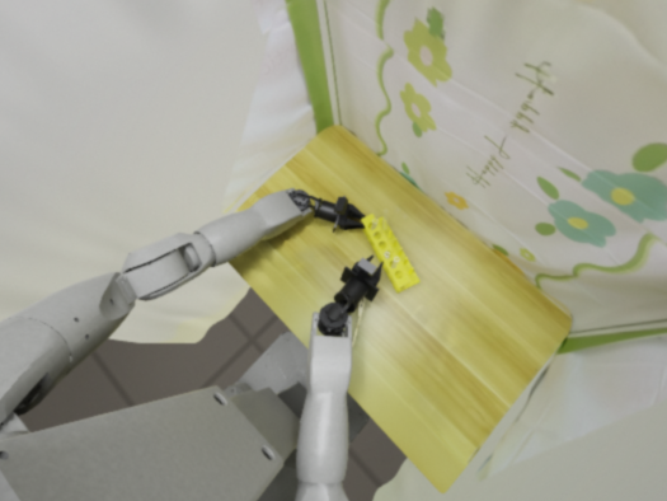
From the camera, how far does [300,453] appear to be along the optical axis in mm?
742

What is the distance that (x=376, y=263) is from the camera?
1105 mm

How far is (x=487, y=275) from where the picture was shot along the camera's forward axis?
3.467 feet

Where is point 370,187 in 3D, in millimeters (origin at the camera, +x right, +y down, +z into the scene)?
(126, -204, 1170)

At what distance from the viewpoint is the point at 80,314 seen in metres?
0.586

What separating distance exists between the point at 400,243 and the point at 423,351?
32.4 centimetres

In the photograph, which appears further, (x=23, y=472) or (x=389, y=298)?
(x=389, y=298)

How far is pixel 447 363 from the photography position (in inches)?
39.81

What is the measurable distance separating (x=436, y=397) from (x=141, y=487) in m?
0.802

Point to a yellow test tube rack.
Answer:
[403, 279]

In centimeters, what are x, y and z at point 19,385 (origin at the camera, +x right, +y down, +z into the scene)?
(-36.1, 15.7, 45.7)

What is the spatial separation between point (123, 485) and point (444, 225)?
3.190 feet

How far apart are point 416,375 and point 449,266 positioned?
1.083 ft

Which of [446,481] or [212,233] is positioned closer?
[212,233]

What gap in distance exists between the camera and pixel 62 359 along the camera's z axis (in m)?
0.534

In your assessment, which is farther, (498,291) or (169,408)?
(498,291)

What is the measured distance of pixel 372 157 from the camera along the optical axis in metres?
1.196

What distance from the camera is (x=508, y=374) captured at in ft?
3.230
